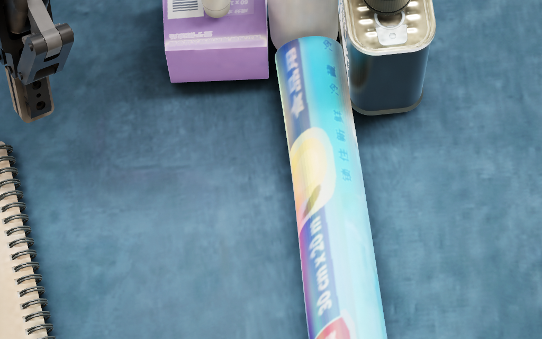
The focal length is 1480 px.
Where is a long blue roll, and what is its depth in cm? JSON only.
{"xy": [341, 258], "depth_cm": 89.9}
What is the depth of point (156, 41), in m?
1.011
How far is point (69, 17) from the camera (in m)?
1.020
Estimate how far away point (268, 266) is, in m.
0.943
